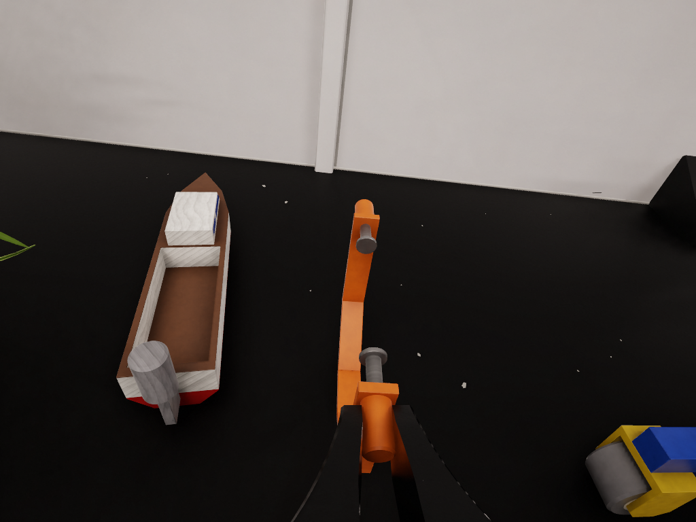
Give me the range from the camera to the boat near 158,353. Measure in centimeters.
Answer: 18.7
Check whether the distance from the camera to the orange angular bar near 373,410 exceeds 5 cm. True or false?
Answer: True
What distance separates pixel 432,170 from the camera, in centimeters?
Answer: 50.3
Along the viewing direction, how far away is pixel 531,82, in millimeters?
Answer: 431
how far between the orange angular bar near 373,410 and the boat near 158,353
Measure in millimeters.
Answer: 116
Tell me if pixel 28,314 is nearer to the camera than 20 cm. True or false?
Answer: False
